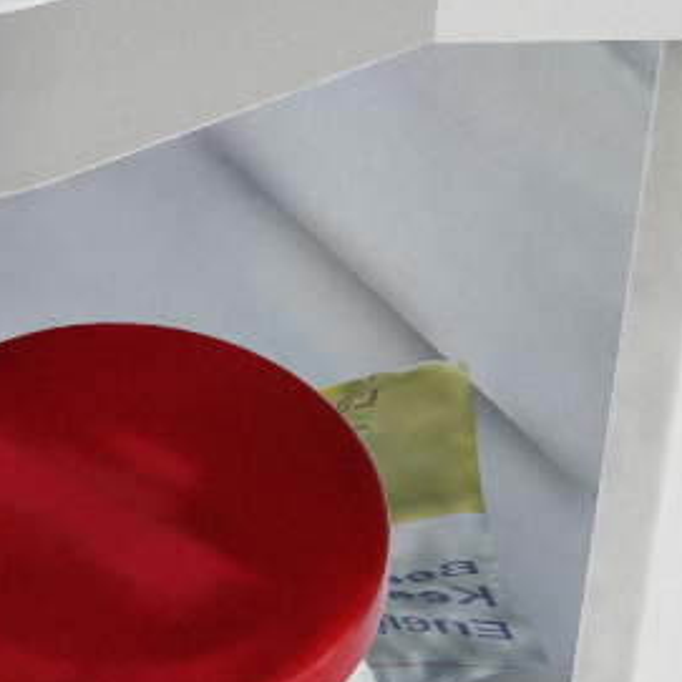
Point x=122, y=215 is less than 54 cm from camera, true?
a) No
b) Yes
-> a) No
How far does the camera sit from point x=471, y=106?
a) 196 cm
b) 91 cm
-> b) 91 cm
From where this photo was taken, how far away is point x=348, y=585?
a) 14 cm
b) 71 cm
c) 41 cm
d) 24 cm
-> b) 71 cm
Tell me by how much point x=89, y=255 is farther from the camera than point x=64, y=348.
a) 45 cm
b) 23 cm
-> b) 23 cm
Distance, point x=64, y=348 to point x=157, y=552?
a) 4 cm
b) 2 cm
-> a) 4 cm
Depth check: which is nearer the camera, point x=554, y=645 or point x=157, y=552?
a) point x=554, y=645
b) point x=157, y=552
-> b) point x=157, y=552
